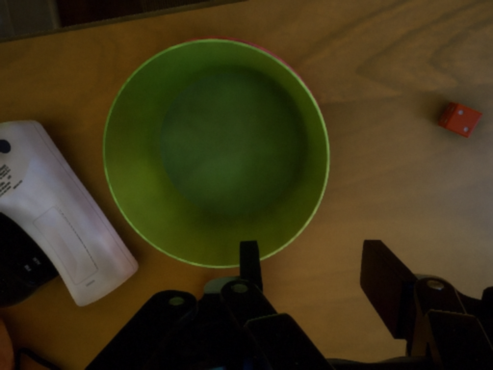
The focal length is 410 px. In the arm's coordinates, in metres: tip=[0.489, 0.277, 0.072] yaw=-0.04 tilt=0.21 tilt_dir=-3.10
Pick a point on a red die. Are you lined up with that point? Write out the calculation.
Red die: at (468, 118)
Spot straight below the gripper: (310, 192)
Offset right in the picture ≈ 0.084 m
Offset up in the picture ≈ 0.051 m
Picture right, in the arm's axes = (cos(yaw), sin(yaw)) = (cos(-0.04), sin(-0.04)) = (0.999, -0.040)
Picture up, in the arm's axes = (-sin(yaw), cos(yaw)) = (0.040, 0.999)
Move = offset right × picture right + offset up × picture up = 0.084 × (0.999, -0.040) + 0.051 × (0.040, 0.999) = (0.086, 0.048) m
New position = tip + move = (0.489, 0.277) + (0.086, 0.048) = (0.575, 0.325) m
Distance to move = √(0.086² + 0.048²) = 0.098 m
Lined up (within 0.02 m)? 0.098 ≥ 0.02, so no
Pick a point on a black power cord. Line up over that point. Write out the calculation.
Black power cord: at (16, 367)
Spot straight below the gripper: (310, 192)
Offset right in the picture ≈ -0.238 m
Offset up in the picture ≈ -0.168 m
Picture right, in the arm's axes = (cos(yaw), sin(yaw)) = (cos(-0.04), sin(-0.04)) = (0.999, -0.040)
Picture up, in the arm's axes = (-sin(yaw), cos(yaw)) = (0.040, 0.999)
Move = offset right × picture right + offset up × picture up = -0.238 × (0.999, -0.040) + (-0.168) × (0.040, 0.999) = (-0.244, -0.158) m
New position = tip + move = (0.489, 0.277) + (-0.244, -0.158) = (0.245, 0.119) m
Distance to move = √((-0.244)² + (-0.158)²) = 0.291 m
Lined up already (within 0.02 m)? 0.291 ≥ 0.02, so no
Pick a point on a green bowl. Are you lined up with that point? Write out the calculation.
Green bowl: at (246, 138)
Spot straight below the gripper: (310, 192)
Offset right in the picture ≈ -0.041 m
Offset up in the picture ≈ 0.036 m
Picture right, in the arm's axes = (cos(yaw), sin(yaw)) = (cos(-0.04), sin(-0.04)) = (0.999, -0.040)
Picture up, in the arm's axes = (-sin(yaw), cos(yaw)) = (0.040, 0.999)
Move = offset right × picture right + offset up × picture up = -0.041 × (0.999, -0.040) + 0.036 × (0.040, 0.999) = (-0.040, 0.038) m
New position = tip + move = (0.489, 0.277) + (-0.040, 0.038) = (0.449, 0.315) m
Distance to move = √((-0.040)² + 0.038²) = 0.055 m
Lined up (within 0.02 m)? 0.055 ≥ 0.02, so no
